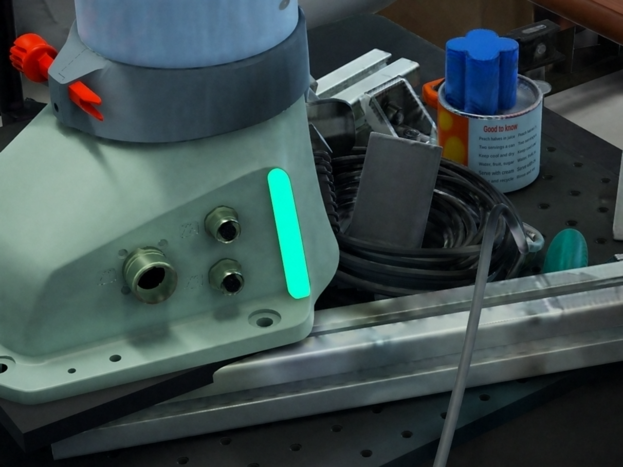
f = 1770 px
Is the blue flower-shaped block near (470, 82) in excess of 70 centimetres from the lens?
(a) Yes (b) No
Answer: a
The gray cylinder near (405, 205): how much farther than the spot at (87, 375)?
(a) 15.1 centimetres (b) 2.3 centimetres (c) 4.3 centimetres (d) 8.1 centimetres
Answer: a
Depth to the spot at (512, 236), please.
(a) 438.4 centimetres (b) 47.6 centimetres (c) 209.1 centimetres (d) 99.7 centimetres
Answer: d
which is deeper the spot at (514, 364) or the spot at (616, 16)
(a) the spot at (514, 364) (b) the spot at (616, 16)
Answer: b
Let me know whether the spot at (570, 321) is farther from the camera than 200 centimetres.
(a) No (b) Yes
Answer: a
If you stretched a string from the spot at (296, 419) straight to the spot at (470, 422), how long would it be?
(a) 19.1 centimetres (b) 8.9 centimetres
Answer: b
